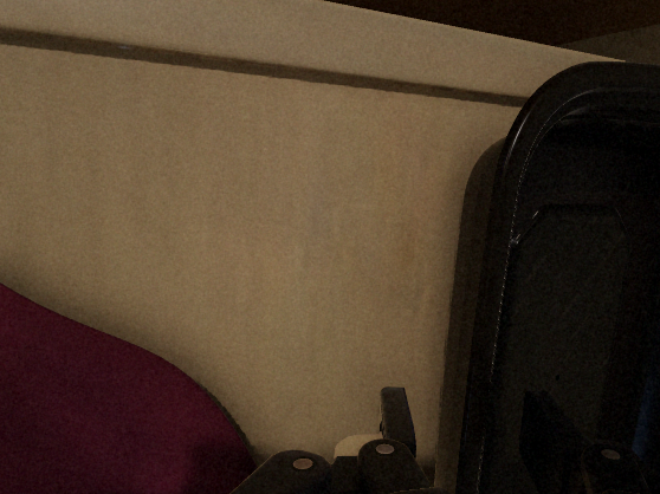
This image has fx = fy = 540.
how much further forward from fingertips to the spot at (386, 6)
(Unit: meters) Answer in JSON. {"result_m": 0.335}
I'm aiming for the spot at (556, 66): left or right from here? Answer in JSON. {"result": "right"}
Suppose you drive the end effector forward by 0.12 meters. Would you still come up short of the spot at (639, 325)? Answer in JSON. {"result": false}
What forward distance along the gripper's pointing direction separates the fingertips from the spot at (556, 66)? (Unit: meters) Answer in JSON. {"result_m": 0.044}
how much do we shift the wrist sideways to center the fingers on the spot at (639, 325)
(Unit: meters) Answer in JSON. Count right as positive. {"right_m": 0.094}
